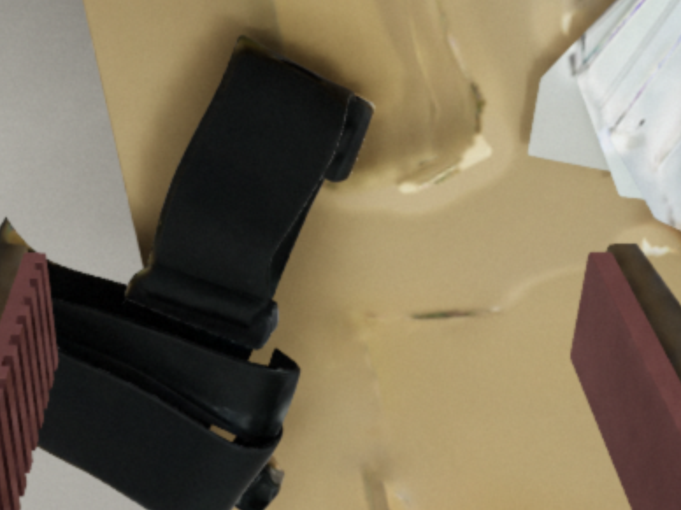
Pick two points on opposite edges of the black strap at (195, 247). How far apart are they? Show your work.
True size: about 14.4 cm
Edge pixels: (133, 500), (247, 37)
Apparent size = sqrt((247 - 133)^2 + (500 - 37)^2) = 477 px
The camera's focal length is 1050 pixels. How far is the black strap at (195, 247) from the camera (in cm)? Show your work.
Distance from the camera = focal length * true size / apparent size = 1050 * 14.4 / 477 = 31.7 cm
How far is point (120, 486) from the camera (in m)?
0.319
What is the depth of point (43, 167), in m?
1.147
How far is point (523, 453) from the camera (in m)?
0.364
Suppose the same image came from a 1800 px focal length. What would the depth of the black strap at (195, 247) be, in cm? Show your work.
Distance from the camera = focal length * true size / apparent size = 1800 * 14.4 / 477 = 54.3 cm
